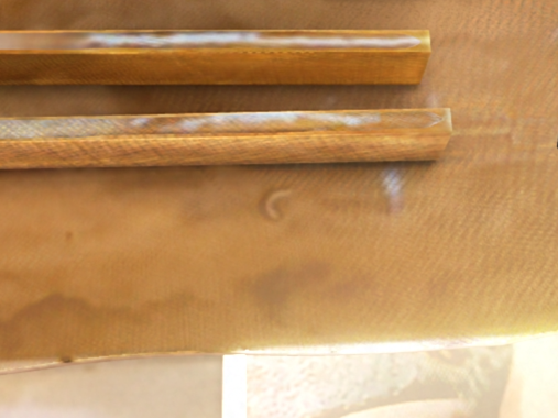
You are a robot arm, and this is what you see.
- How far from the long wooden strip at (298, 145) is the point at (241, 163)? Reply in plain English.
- My estimate is 4.6 cm.
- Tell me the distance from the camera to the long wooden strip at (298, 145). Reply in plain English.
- I'd estimate 51.3 cm.
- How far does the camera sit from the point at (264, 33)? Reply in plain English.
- 52.4 cm from the camera.
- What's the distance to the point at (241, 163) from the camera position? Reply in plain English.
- Its depth is about 53.7 cm.
